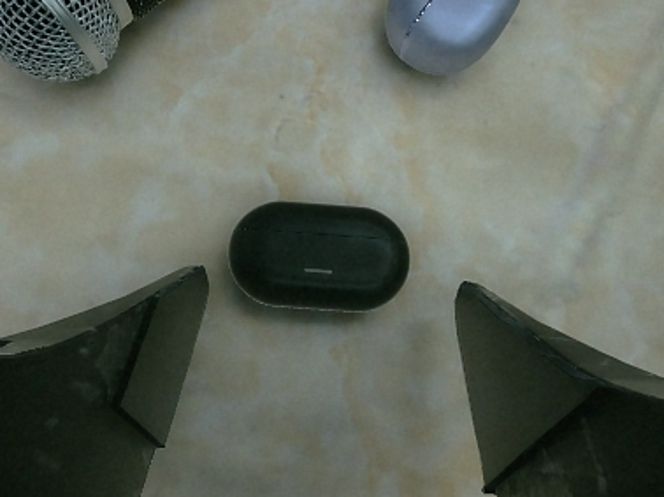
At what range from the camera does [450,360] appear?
169 millimetres

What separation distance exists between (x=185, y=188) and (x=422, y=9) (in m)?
0.118

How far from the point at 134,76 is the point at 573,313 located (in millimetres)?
211

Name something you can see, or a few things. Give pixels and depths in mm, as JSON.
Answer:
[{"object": "black charging case", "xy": [295, 260], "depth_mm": 149}, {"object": "lavender charging case", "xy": [447, 4], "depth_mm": 169}]

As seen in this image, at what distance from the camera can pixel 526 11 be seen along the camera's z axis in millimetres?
203

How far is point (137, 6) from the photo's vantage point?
169 mm

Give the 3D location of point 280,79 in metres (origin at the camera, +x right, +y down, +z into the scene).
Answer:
(-0.023, -0.074, 0.190)

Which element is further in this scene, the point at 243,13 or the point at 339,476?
the point at 243,13

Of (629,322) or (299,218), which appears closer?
(299,218)

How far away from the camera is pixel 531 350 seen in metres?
0.092

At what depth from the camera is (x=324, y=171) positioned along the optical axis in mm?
182

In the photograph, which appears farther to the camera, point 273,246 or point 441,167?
point 441,167

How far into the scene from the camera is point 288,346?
0.167 meters

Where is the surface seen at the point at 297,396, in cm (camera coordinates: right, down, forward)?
(-1.4, 5.7, 16.3)

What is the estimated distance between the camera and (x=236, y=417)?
0.526 ft

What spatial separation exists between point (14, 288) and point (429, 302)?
0.166m

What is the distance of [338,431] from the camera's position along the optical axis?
0.530 feet

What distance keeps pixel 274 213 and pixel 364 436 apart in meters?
0.091
